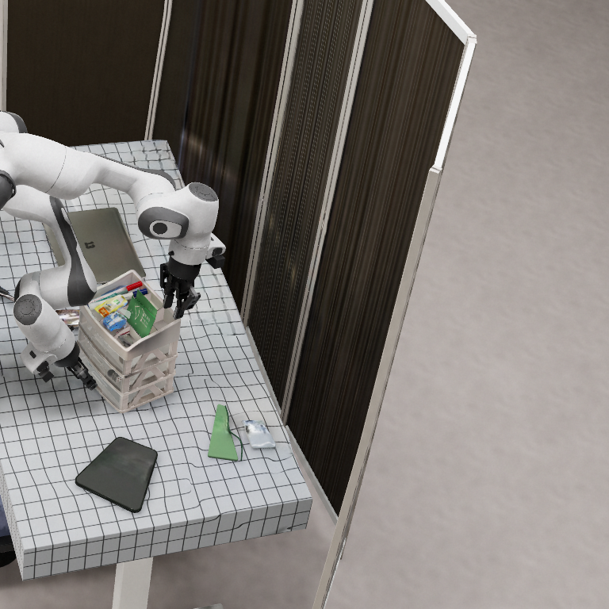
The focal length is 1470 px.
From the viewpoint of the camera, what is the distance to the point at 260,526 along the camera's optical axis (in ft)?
11.345

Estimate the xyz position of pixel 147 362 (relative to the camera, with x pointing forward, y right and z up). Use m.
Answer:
(3.522, -0.374, -0.139)

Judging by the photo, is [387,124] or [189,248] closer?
[189,248]

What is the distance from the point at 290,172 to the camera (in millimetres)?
4252

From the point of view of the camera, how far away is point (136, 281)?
358.5cm

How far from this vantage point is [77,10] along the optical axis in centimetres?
441.7

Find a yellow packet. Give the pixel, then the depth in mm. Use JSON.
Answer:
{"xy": [111, 304], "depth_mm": 3519}

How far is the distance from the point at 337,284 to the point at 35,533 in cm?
115.3

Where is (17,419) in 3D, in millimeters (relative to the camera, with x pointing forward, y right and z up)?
(3503, -681, -272)

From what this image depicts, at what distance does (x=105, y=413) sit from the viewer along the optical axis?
3.558m

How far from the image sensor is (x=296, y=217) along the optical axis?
4.231 meters

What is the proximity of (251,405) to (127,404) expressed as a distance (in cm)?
31.1

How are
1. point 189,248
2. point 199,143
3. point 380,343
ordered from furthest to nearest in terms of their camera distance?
1. point 199,143
2. point 380,343
3. point 189,248

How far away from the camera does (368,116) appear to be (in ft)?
12.006

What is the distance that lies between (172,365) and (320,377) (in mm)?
735

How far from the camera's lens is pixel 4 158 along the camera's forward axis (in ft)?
10.124

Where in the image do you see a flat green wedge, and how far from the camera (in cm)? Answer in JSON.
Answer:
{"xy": [224, 436], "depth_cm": 354.9}

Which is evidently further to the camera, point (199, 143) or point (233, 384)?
point (199, 143)

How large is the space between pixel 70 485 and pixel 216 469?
1.132 ft
